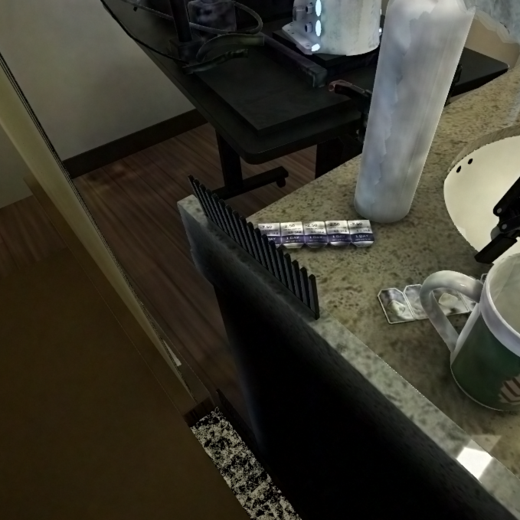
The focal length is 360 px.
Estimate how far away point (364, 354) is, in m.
0.254
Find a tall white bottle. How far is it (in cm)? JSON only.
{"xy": [425, 31], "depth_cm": 28.8}
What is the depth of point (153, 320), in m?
1.278
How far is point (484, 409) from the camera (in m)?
0.302
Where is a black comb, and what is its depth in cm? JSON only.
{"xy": [250, 237], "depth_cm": 28.1}
